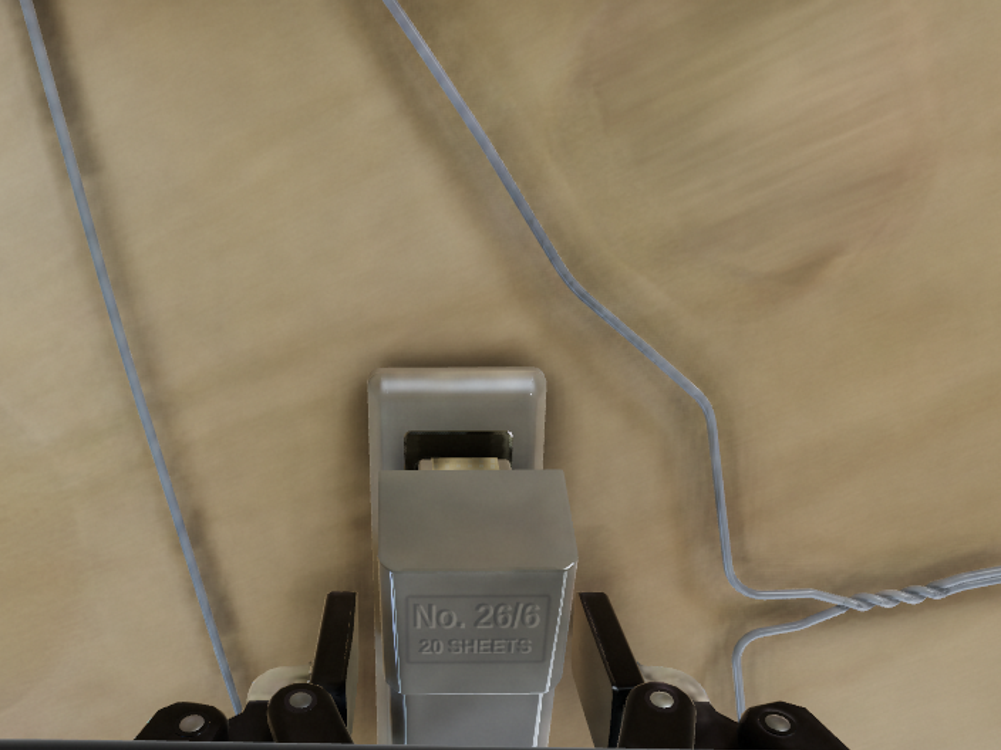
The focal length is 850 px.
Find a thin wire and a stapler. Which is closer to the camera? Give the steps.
Thin wire: at (940, 591), depth ≈ 20.0 cm
Stapler: at (512, 558), depth ≈ 13.7 cm
Comparison: 13.7 < 20.0
Answer: stapler
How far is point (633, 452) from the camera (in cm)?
19.6
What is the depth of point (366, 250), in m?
0.180
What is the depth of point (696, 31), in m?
0.166
